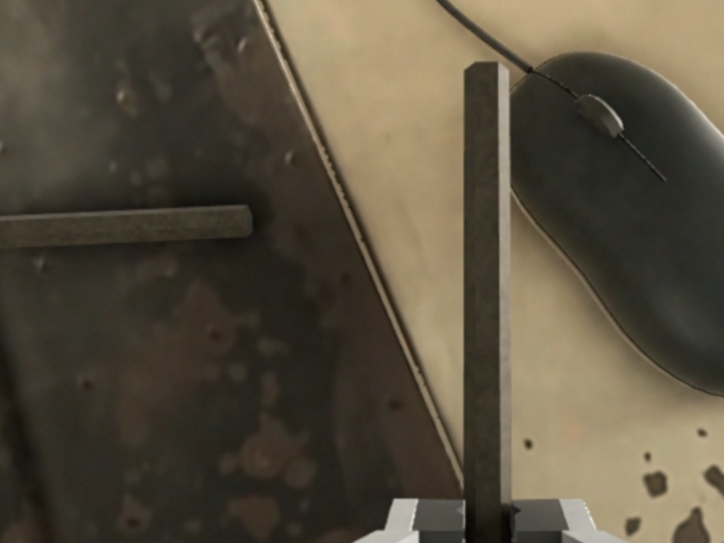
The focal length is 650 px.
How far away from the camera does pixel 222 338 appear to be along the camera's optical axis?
21.1 cm

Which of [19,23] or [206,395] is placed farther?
[19,23]

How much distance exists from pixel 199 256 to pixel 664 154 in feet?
0.476

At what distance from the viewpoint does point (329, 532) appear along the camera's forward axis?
0.644ft

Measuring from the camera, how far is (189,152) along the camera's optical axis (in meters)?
0.223

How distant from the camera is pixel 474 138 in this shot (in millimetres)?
137

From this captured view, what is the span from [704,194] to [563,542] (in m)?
0.105

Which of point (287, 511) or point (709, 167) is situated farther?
point (287, 511)

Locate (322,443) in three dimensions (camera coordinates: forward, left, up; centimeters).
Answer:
(20.1, 1.1, -5.2)

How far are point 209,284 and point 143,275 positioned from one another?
0.021m

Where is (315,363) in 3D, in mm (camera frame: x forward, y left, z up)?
(205, 13, -29)

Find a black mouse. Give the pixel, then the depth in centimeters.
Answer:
(700,251), 16.2 centimeters

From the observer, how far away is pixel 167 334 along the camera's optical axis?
0.215 metres

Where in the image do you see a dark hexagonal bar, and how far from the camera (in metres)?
(493, 524), 0.127 metres

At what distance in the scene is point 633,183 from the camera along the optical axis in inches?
6.66

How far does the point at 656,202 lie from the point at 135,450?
6.72 inches

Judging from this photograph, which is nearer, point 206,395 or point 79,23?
point 206,395

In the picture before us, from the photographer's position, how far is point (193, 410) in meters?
0.210

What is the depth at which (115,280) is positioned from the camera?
0.221 metres
